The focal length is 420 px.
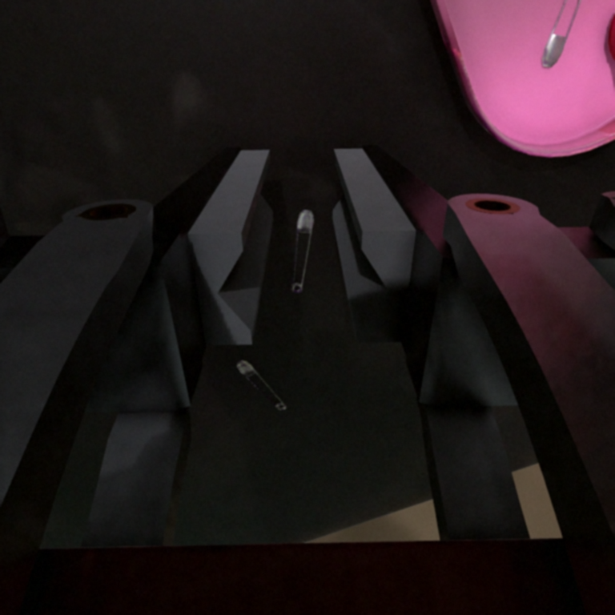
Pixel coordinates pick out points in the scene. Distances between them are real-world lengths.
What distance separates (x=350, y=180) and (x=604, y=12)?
3.66 inches

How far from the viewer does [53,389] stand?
0.075 feet

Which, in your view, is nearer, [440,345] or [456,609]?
[456,609]

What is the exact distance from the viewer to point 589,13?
0.368ft

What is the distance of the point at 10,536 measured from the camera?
0.02 meters

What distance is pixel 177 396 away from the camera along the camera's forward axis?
5.7cm

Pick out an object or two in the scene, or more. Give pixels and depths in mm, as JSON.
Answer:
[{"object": "silver safety pin", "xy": [303, 220], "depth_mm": 136}]

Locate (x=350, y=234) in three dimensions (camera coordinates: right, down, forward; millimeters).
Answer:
(10, -16, 95)

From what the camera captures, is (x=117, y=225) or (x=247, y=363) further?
(x=247, y=363)

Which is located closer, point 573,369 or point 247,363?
point 573,369

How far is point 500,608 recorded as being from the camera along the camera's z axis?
0.02 metres

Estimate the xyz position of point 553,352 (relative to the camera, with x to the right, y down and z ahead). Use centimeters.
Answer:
(1.5, 0.3, 2.5)

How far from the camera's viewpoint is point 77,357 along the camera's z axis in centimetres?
2.7

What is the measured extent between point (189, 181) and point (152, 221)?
0.03 m

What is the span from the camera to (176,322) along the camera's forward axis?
5.4 centimetres

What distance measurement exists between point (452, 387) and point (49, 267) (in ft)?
0.16

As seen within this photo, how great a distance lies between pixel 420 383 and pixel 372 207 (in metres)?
0.03

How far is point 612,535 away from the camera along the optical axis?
1.6 centimetres
